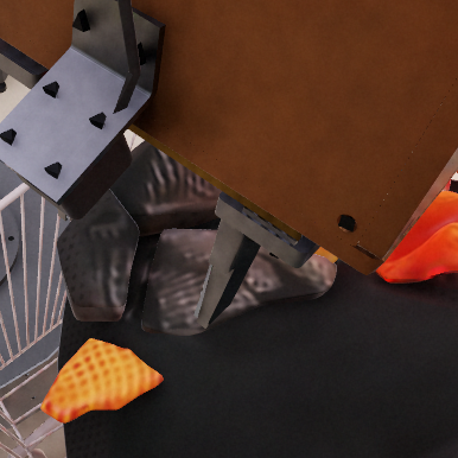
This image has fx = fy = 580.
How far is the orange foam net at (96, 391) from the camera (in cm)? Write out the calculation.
Real size: about 6.0 cm
Endpoints: (72, 419), (132, 351)
Size in the image = sqrt((132 - 72)^2 + (419 - 351)^2) = 91 px
Depth = focal length * real size / size in the image = 580 * 6.0 / 91 = 38.2 cm
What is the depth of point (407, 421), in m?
0.34
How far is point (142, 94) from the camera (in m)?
0.14
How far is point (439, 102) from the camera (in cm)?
9.6
